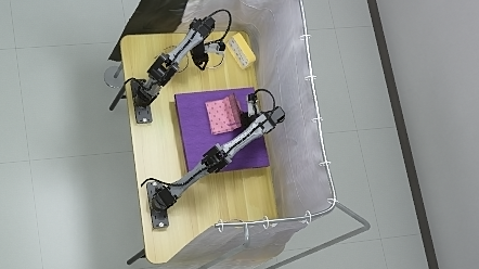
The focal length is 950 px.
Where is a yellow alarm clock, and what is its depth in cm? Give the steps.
Location: (237, 52)
Edge pixels: (231, 37), (250, 65)
Apparent span = √((250 - 231)² + (65 - 37)²) = 34 px
Real span ≈ 15.7 cm
Depth = focal length · real span / apparent span = 950 · 15.7 / 34 = 438.7 cm
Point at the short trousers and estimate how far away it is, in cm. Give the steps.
Location: (220, 110)
Edge pixels: (220, 99), (230, 131)
Apparent span = √((230 - 220)² + (131 - 99)²) = 34 px
Real span ≈ 14.4 cm
Depth = focal length · real span / apparent span = 950 · 14.4 / 34 = 402.4 cm
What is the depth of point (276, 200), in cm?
415.2
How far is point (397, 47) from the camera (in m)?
5.170
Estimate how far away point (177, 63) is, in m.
3.712
